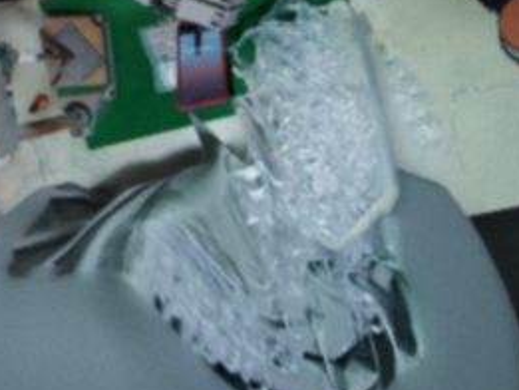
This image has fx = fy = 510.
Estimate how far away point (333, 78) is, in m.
0.804
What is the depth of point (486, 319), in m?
0.902
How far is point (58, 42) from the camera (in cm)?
84.6
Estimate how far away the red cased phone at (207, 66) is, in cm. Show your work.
Physical span ≈ 8.0 cm
Edges: (177, 66), (226, 66)
Span in the image = 226 − 177 = 49 px
Depth = focal length × physical span / span in the image = 510 × 8.0 / 49 = 83.3 cm
